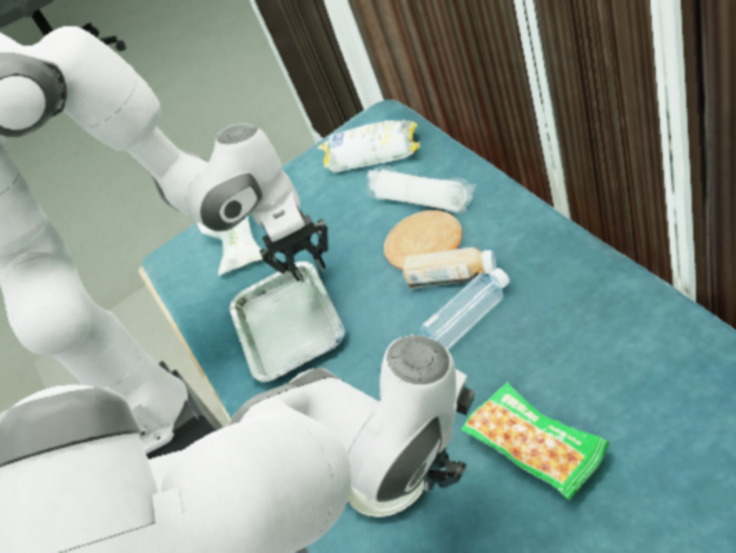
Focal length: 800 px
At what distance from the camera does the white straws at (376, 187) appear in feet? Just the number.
5.4
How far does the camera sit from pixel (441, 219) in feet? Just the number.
5.1
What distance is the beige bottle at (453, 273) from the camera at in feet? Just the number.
4.6
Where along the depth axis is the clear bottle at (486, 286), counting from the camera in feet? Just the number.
4.4
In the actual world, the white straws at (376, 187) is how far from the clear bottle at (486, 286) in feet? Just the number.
1.3
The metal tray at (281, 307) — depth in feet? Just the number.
5.1
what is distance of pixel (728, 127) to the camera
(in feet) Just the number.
3.4
